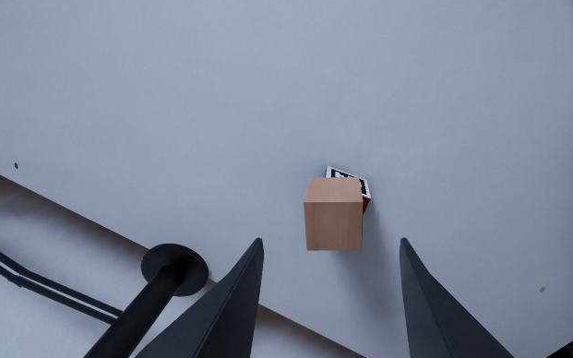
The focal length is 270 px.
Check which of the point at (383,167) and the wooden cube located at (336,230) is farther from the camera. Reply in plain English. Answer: Of the pair the point at (383,167) and the wooden cube located at (336,230), the one farther out is the point at (383,167).
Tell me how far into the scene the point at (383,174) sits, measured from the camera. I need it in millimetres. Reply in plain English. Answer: Measured from the camera, the point at (383,174) is 245 mm away.
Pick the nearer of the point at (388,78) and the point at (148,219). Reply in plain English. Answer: Of the point at (148,219) and the point at (388,78), the one nearer the lens is the point at (388,78).
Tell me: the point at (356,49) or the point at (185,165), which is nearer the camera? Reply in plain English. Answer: When the point at (356,49) and the point at (185,165) are compared by distance to the camera, the closer is the point at (356,49).
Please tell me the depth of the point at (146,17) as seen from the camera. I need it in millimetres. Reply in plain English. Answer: As far as I can tell, the point at (146,17) is 240 mm from the camera.
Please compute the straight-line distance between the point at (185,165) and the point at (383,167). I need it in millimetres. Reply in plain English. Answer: A straight line from the point at (185,165) to the point at (383,167) would be 184 mm long.
